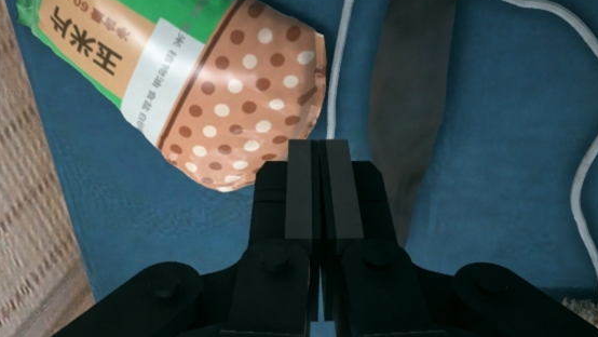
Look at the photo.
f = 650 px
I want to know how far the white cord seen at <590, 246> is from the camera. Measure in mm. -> 353 mm
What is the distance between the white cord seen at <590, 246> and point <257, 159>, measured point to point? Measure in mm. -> 187 mm
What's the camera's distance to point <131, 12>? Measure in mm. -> 309 mm
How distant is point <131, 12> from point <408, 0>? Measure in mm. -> 133 mm
